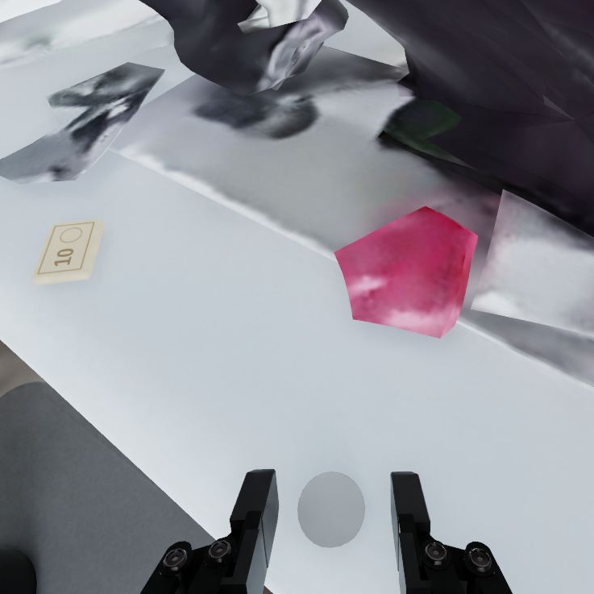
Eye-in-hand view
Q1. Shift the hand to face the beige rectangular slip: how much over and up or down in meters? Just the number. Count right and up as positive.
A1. [-0.14, +0.06]

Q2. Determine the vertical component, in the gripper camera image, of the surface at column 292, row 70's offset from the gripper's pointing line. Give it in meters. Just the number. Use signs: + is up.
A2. +0.16

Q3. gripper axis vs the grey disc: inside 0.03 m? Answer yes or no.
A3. Yes

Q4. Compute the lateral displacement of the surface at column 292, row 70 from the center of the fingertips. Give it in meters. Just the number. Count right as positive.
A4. -0.03

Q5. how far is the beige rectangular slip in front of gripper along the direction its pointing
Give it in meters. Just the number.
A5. 0.09

